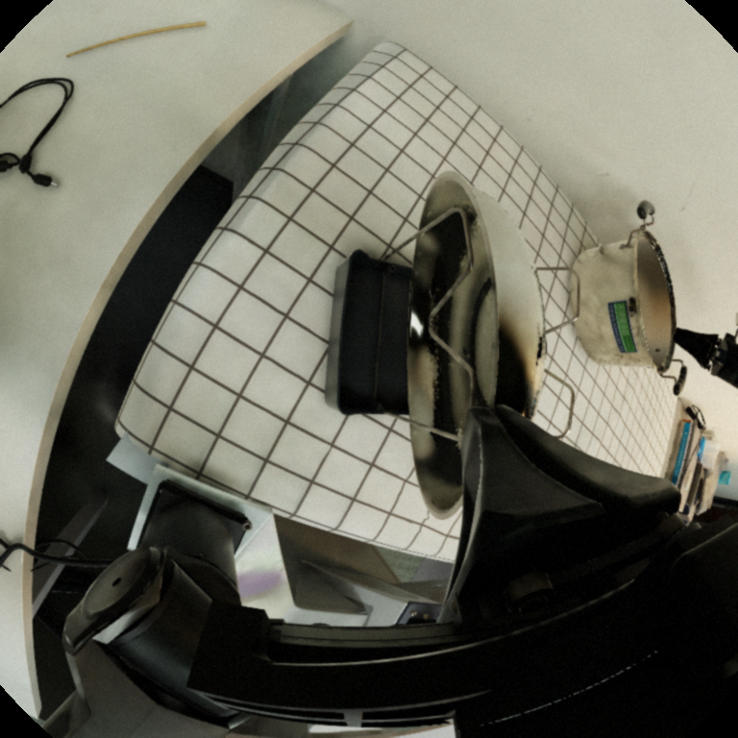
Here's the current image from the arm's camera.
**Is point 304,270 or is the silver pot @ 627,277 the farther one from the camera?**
silver pot @ 627,277

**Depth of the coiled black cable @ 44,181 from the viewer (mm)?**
169

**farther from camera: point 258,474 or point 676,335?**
point 676,335

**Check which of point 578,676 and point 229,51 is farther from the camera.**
point 229,51

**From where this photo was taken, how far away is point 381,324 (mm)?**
316

